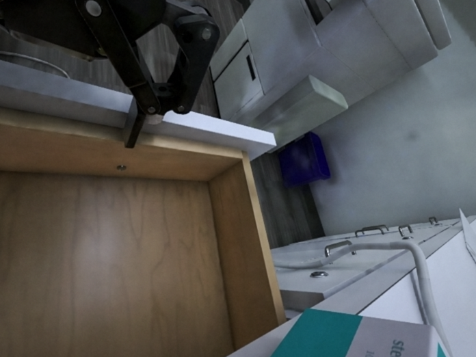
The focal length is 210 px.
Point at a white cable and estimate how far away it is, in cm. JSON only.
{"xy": [438, 324], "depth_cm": 19.7}
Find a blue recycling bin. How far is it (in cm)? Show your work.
Pixel: (308, 160)
Edges: (297, 140), (308, 183)
Size in the image = sqrt((308 - 297)^2 + (183 - 140)^2) = 44 px
Physical size ≈ 34.3 cm
Depth = focal length * physical size / size in the image = 210 * 34.3 / 44 = 163.7 cm
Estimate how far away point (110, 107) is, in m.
0.154
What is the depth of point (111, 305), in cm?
19.6
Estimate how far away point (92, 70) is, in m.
1.061
